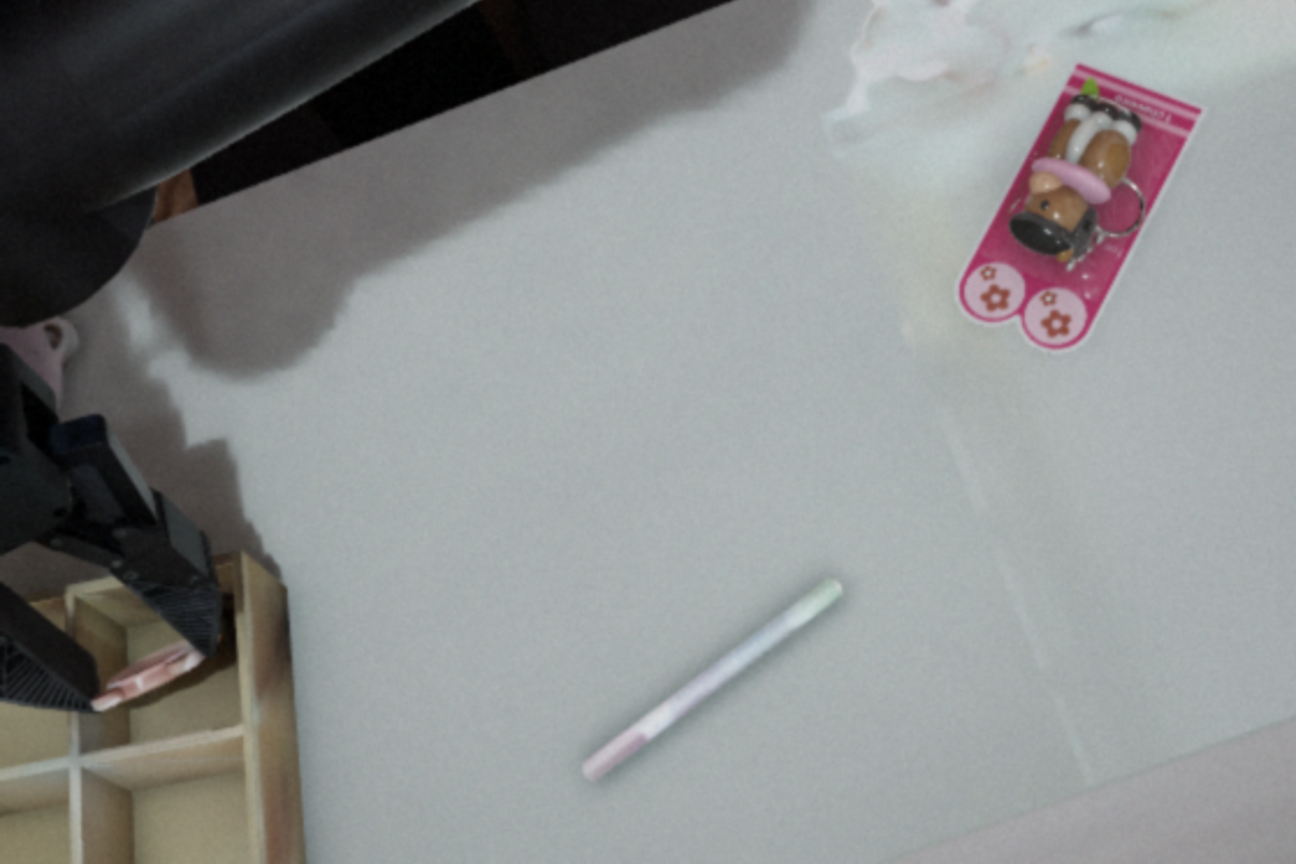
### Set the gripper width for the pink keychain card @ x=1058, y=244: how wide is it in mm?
62 millimeters

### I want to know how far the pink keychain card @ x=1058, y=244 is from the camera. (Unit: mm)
826 millimeters

